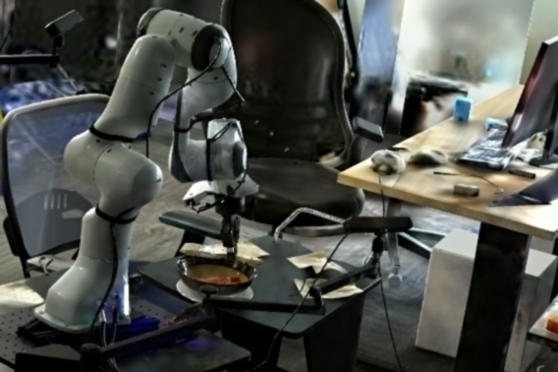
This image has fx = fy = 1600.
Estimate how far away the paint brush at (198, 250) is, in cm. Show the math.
Real span ≈ 11.5 cm
Endpoints: (181, 247), (226, 255)
Apparent span = sqrt((226 - 181)^2 + (255 - 247)^2) = 46 px
Distance = focal length * real span / apparent span = 1600 * 11.5 / 46 = 400.0 cm
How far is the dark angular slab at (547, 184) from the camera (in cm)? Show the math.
Real span ≈ 8.1 cm
Endpoints: (544, 175), (554, 199)
Apparent span = sqrt((554 - 544)^2 + (199 - 175)^2) = 26 px
Distance = focal length * real span / apparent span = 1600 * 8.1 / 26 = 498.5 cm
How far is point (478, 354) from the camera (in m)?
5.244
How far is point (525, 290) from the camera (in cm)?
538.2
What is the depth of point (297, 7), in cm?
563.3
